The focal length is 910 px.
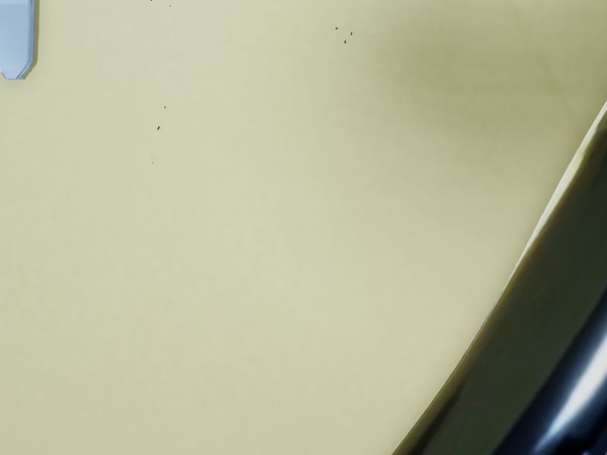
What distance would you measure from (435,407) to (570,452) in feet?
0.16

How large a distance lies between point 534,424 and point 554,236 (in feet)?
0.18

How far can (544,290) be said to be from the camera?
0.779 feet

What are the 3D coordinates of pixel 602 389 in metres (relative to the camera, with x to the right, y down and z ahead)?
(0.070, 0.038, 0.211)

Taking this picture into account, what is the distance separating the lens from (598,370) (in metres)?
0.21

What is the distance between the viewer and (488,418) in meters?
0.23

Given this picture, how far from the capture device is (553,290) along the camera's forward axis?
235 mm

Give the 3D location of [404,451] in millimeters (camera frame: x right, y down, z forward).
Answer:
(28, 62, 248)

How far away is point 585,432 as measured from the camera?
20.9 cm

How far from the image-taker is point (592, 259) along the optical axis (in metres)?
0.23

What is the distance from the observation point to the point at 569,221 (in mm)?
243

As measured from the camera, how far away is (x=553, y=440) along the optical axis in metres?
0.21

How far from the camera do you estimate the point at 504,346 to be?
0.24m

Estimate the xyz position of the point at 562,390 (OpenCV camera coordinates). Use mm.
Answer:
(63, 40, 217)
